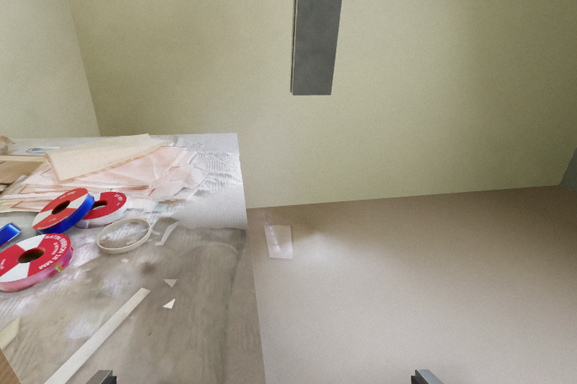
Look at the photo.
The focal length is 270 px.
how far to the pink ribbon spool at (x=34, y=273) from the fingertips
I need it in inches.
14.9 in.
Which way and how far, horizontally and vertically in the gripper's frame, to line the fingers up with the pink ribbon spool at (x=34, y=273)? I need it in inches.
Left by 11.1 in; down by 1.3 in.
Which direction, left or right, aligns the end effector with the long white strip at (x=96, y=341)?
Left.
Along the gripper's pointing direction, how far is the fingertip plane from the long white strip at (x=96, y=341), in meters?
0.192 m.
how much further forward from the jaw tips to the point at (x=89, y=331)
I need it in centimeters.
20.4 cm.
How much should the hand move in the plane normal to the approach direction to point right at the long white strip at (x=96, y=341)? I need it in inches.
Left by 6.6 in; down by 3.3 in.
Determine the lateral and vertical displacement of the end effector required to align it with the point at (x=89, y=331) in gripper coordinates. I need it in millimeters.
Left by 182 mm; down by 81 mm.
